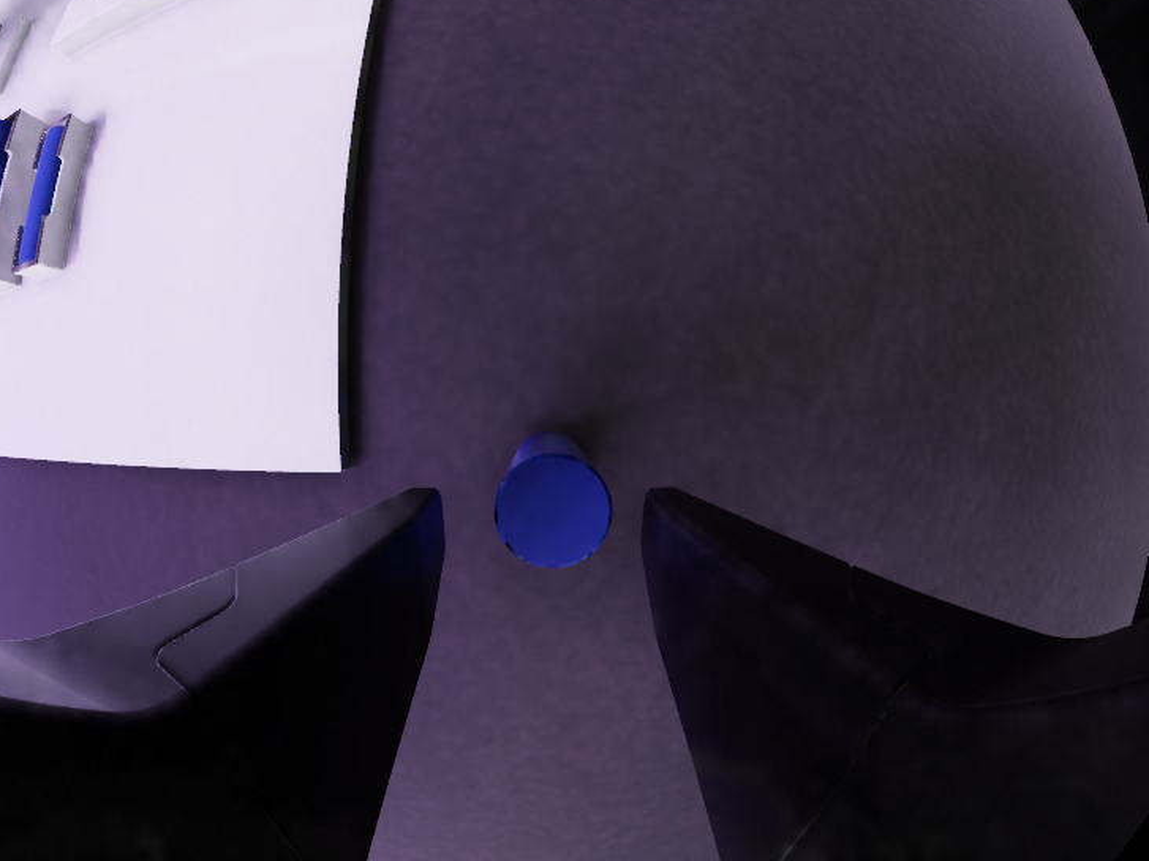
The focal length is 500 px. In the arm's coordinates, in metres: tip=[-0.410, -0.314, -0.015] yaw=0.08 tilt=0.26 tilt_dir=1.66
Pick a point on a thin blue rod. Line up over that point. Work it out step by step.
Thin blue rod: at (45, 169)
Spot straight below the gripper: (542, 479)
Gap right in the image ≈ -0.164 m
Gap up in the image ≈ 0.094 m
Image right, in the arm's axes = (cos(yaw), sin(yaw)) = (cos(0.08), sin(0.08)) = (0.997, 0.080)
Image up, in the arm's axes = (-sin(yaw), cos(yaw)) = (-0.080, 0.997)
Move = gap right × image right + gap up × image up = -0.164 × (0.997, 0.080) + 0.094 × (-0.080, 0.997) = (-0.171, 0.081) m
New position = tip + move = (-0.410, -0.314) + (-0.171, 0.081) = (-0.581, -0.233) m
Length of the move = √((-0.171)² + 0.081²) = 0.189 m
Lined up to begin with (within 0.02 m)? 0.189 ≥ 0.02, so no
